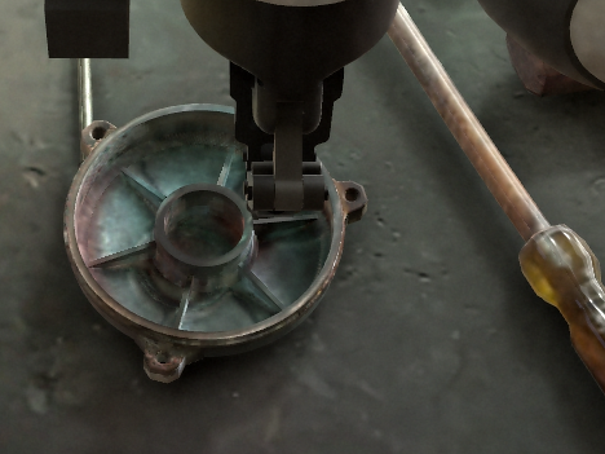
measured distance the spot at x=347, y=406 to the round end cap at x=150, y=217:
11 centimeters
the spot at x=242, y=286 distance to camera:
82 centimeters
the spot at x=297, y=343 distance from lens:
81 centimeters
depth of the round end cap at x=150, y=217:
83 centimeters
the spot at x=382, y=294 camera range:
83 centimeters
